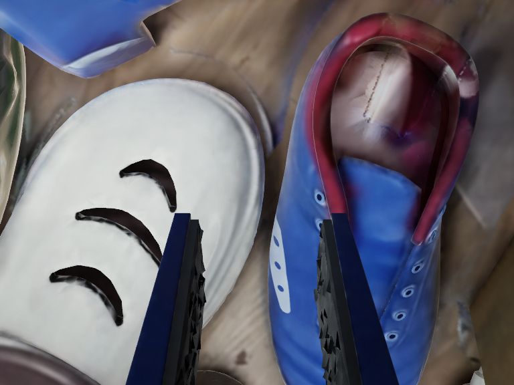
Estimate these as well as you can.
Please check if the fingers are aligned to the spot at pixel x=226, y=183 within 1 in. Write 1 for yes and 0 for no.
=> 0
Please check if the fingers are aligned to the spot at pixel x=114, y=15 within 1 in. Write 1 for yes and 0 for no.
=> 0
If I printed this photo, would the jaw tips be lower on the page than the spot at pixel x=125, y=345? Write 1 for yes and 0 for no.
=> 0.
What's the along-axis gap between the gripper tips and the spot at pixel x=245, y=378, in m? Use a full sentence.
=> The fingertips would come level with the spot at pixel x=245, y=378 after a forward move of 0.111 m.
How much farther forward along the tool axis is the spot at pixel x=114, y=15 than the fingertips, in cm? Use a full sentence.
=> For the fingertips to be even with the spot at pixel x=114, y=15, the arm must advance 13.8 cm.
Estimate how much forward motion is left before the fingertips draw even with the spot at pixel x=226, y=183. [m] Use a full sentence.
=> Ignoring sideways offset, the spot at pixel x=226, y=183 is ahead of the fingertips along the tool axis by 0.121 m.
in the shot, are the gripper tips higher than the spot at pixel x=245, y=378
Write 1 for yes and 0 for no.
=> 1.
